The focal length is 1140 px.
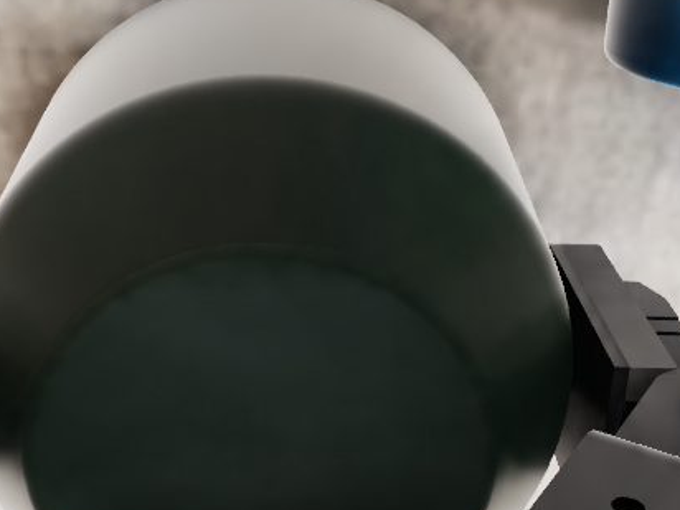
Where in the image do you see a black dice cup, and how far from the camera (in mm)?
[372,253], 108 mm

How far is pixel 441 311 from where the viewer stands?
0.110m

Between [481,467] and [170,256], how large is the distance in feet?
0.124

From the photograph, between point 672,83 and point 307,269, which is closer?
point 307,269

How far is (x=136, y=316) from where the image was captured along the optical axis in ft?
0.352

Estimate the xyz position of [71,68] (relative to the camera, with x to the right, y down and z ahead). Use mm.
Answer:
(-39, -27, 166)

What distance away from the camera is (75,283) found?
109 millimetres

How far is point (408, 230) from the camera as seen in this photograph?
111mm

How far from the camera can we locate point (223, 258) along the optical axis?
10.5 centimetres

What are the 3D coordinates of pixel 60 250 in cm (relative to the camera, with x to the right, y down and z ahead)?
(-2.8, 0.0, 11.2)

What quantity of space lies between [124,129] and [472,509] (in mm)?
52

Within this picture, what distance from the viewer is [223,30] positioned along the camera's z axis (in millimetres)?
135

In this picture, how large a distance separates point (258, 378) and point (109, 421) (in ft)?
0.050

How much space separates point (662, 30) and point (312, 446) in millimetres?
67

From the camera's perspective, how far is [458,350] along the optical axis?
0.362ft

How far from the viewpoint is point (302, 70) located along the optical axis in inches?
4.74

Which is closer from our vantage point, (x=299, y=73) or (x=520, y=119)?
(x=299, y=73)

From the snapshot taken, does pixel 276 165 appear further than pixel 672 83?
No
